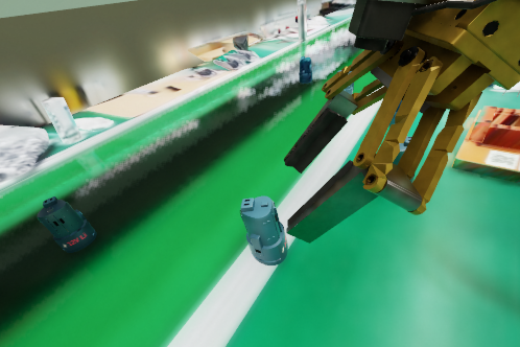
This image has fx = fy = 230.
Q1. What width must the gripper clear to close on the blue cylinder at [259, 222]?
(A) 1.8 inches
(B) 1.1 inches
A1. (A)

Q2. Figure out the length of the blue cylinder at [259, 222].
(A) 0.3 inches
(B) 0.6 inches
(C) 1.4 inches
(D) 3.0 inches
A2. (D)

